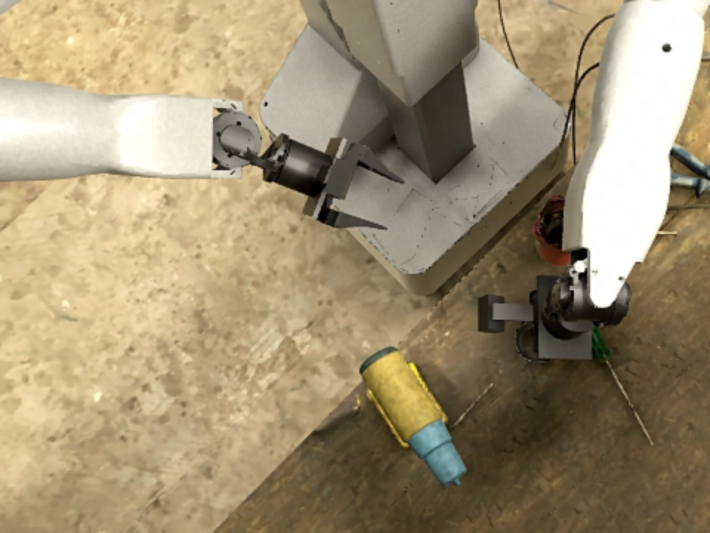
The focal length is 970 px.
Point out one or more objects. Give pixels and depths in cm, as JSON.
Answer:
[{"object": "blue grey side cutter pliers", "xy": [691, 160], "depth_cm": 132.3}, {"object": "green handled screwdriver", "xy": [604, 351], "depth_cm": 127.5}]

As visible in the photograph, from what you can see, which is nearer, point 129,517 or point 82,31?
point 129,517

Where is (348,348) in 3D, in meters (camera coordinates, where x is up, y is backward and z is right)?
(-0.191, -2.256, -0.015)

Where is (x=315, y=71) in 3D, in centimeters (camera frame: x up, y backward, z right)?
(39.6, -197.2, -8.0)

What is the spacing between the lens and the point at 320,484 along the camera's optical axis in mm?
1314

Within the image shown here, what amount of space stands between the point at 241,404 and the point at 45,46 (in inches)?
44.30

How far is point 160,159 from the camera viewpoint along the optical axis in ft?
3.485

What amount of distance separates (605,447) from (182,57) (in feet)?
5.522

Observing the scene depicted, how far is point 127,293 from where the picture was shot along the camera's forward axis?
2386 millimetres

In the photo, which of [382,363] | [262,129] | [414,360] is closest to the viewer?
[382,363]

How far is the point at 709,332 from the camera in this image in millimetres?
1278

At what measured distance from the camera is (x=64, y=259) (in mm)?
2439

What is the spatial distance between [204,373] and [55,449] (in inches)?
15.63

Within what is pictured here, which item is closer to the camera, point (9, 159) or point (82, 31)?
point (9, 159)

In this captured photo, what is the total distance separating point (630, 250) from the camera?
3.302 ft

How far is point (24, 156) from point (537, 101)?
1346mm

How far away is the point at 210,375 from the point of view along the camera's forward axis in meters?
2.296

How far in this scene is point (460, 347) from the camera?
4.362 ft
